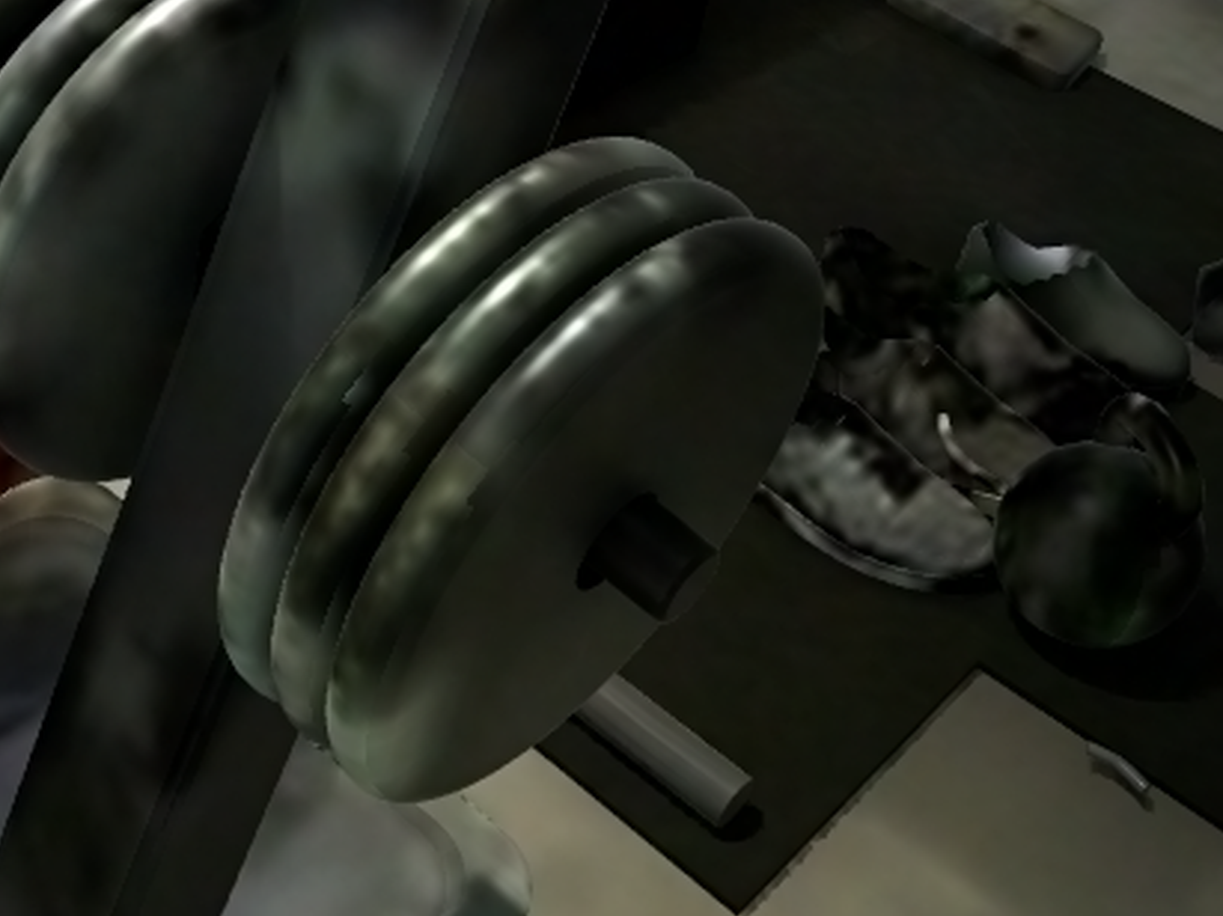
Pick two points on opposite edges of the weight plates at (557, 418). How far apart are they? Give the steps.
Real size ≈ 14.7 cm
Edges: (283, 710), (751, 214)
Size in pixels = √((751 − 283)² + (710 − 214)²) = 682 px
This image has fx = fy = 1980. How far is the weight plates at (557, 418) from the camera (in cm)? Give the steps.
Depth = focal length × real size / size in pixels = 1980 × 14.7 / 682 = 42.7 cm
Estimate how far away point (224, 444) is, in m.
0.483
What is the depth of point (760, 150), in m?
2.041
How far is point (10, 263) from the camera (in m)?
0.450
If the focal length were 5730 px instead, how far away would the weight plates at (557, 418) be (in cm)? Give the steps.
Depth = focal length × real size / size in pixels = 5730 × 14.7 / 682 = 123.5 cm
